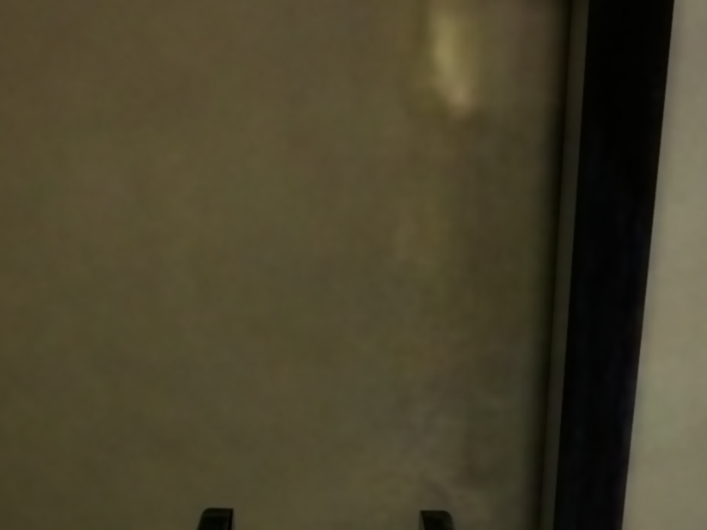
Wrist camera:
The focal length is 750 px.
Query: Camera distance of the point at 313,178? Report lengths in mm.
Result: 203 mm
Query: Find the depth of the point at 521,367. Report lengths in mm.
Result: 214 mm
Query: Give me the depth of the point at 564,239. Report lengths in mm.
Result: 196 mm
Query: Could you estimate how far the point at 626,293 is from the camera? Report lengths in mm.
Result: 191 mm
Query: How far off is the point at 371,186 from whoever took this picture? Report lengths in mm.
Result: 203 mm
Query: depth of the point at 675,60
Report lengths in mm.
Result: 178 mm
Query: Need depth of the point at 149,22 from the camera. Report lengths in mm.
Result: 194 mm
